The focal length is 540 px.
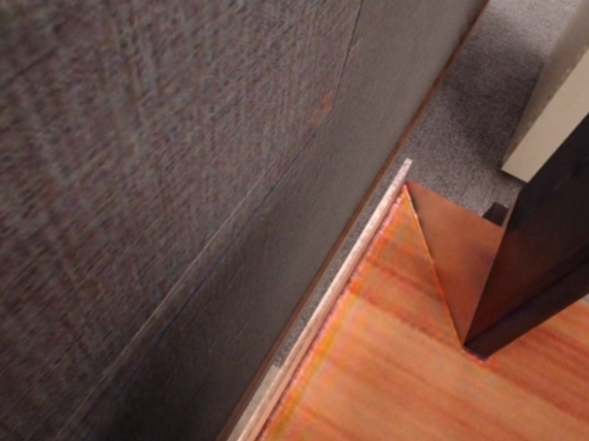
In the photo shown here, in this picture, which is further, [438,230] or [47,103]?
[438,230]

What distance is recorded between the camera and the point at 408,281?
21.9 centimetres

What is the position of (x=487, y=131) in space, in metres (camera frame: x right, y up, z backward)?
(0.377, 0.174, -1.047)

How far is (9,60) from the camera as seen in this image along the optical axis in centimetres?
9.6

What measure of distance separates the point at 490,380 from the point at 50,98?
17.5 centimetres

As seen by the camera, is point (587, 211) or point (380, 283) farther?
point (380, 283)

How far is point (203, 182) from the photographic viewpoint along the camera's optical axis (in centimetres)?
20.6

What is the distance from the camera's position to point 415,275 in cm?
22.1

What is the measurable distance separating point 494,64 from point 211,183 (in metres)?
1.095

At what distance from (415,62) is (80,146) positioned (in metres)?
0.544

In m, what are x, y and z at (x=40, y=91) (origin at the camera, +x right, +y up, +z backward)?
(-0.049, 0.025, -0.106)

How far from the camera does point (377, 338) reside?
20.5 cm

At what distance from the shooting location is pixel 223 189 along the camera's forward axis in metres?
0.230

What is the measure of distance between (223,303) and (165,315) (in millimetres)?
93

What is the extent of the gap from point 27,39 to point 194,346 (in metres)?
0.252

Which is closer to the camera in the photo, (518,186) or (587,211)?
(587,211)

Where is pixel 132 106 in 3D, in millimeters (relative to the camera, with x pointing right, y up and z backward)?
(-40, 29, -137)

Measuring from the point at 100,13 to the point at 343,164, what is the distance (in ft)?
1.311

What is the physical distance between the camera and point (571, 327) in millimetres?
217

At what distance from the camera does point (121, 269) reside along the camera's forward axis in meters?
0.179

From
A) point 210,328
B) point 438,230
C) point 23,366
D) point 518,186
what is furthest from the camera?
point 518,186

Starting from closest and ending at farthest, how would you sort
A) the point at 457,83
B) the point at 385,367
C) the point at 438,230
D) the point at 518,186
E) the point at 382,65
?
1. the point at 385,367
2. the point at 438,230
3. the point at 382,65
4. the point at 518,186
5. the point at 457,83

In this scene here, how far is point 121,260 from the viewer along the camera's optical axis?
6.91 inches
